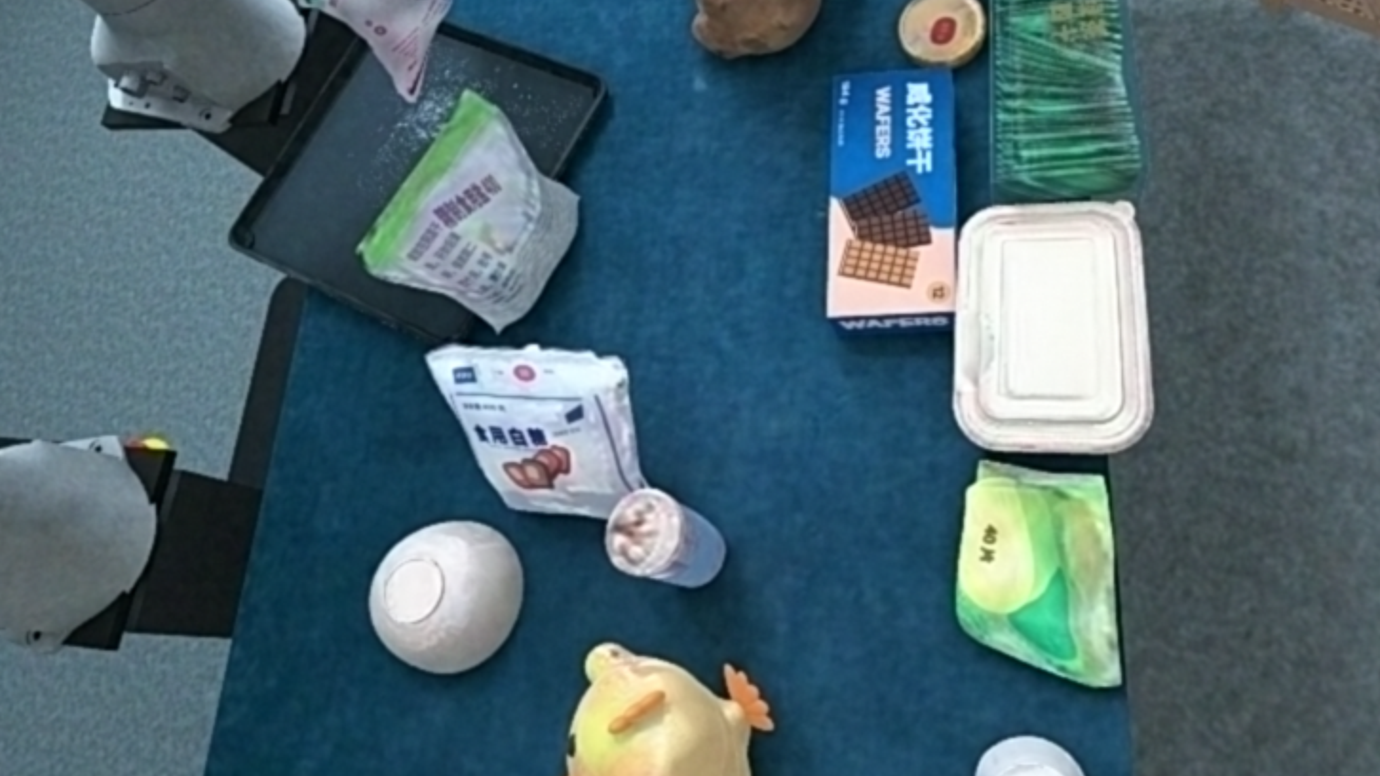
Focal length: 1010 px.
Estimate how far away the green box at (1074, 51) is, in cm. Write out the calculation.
True size ~ 10.6 cm
Endpoints: (990, 52), (1134, 51)
Size in pixels = sqrt((1134 - 990)**2 + (52 - 51)**2) = 144 px
Depth = focal length * true size / size in pixels = 1010 * 10.6 / 144 = 74.3 cm
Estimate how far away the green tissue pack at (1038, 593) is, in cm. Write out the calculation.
True size ~ 13.2 cm
Endpoints: (1038, 472), (1038, 667)
Size in pixels = 667 - 472 = 195 px
Depth = focal length * true size / size in pixels = 1010 * 13.2 / 195 = 68.4 cm
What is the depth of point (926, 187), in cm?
78.5
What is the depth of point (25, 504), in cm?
77.6
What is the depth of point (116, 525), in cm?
84.4
